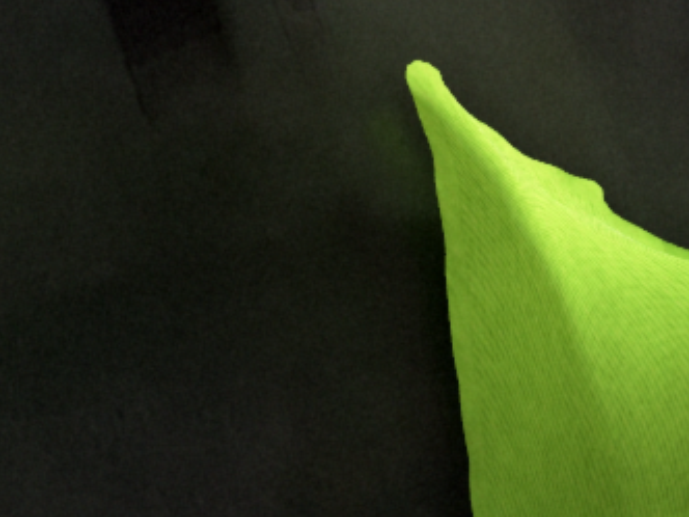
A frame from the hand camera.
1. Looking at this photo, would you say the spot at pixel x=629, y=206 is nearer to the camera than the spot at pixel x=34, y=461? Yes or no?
No
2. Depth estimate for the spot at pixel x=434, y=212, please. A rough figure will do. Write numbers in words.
Nine inches
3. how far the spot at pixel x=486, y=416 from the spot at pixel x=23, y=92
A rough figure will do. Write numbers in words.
Three inches
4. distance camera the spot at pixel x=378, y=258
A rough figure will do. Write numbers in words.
Nine inches
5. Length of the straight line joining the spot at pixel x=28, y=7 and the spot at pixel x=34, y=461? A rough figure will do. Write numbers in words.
Three inches
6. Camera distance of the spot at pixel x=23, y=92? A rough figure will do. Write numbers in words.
Nine inches
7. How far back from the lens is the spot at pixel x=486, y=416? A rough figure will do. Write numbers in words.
Nine inches
